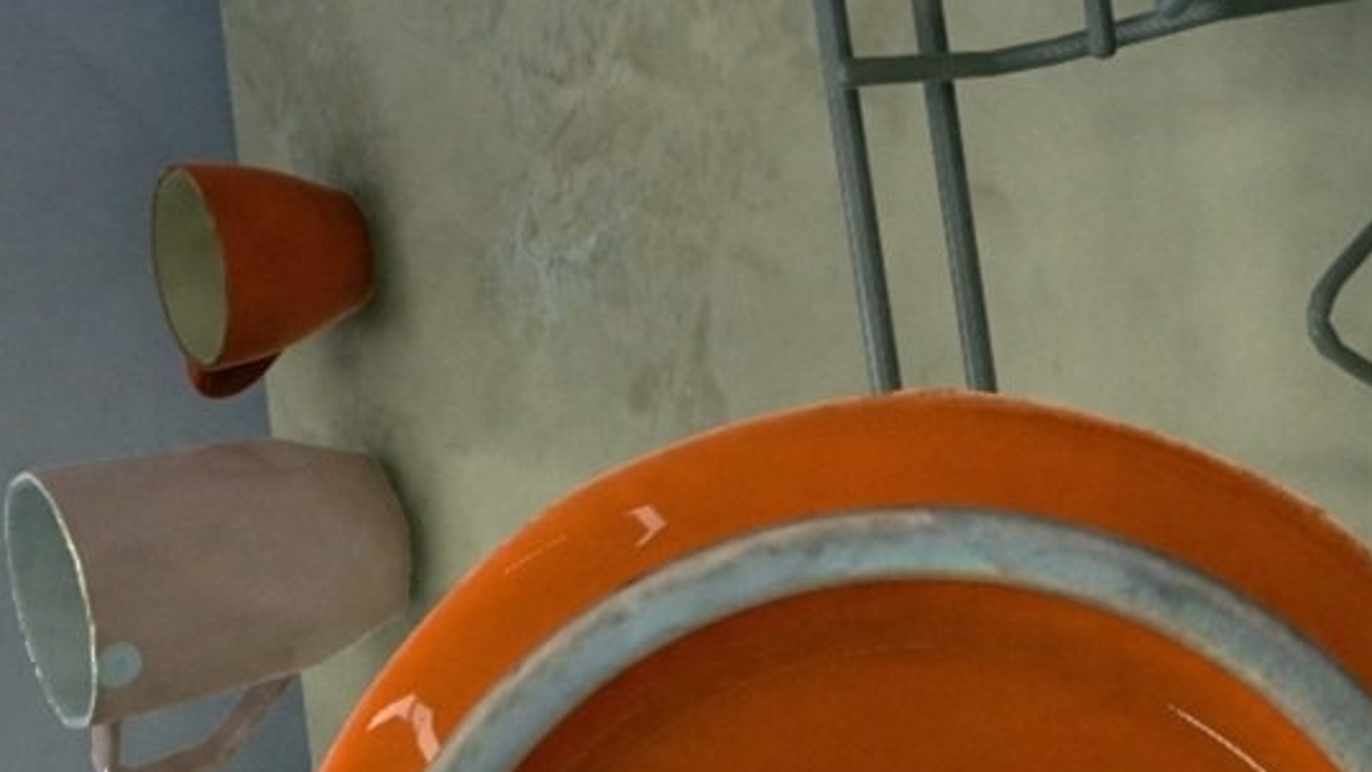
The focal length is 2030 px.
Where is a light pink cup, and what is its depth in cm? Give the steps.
Location: (131, 579)
Endpoints: (26, 641), (408, 586)
Size in pixels = √((408 - 26)² + (641 - 586)²) = 386 px
True size ≈ 12.7 cm
Depth = focal length × true size / size in pixels = 2030 × 12.7 / 386 = 66.8 cm
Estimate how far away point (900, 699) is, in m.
0.120
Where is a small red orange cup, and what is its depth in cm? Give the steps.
Location: (256, 256)
Endpoints: (156, 279), (375, 279)
Size in pixels = 375 - 156 = 219 px
True size ≈ 7.4 cm
Depth = focal length × true size / size in pixels = 2030 × 7.4 / 219 = 68.6 cm
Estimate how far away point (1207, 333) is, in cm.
38.0
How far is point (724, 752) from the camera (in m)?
0.120
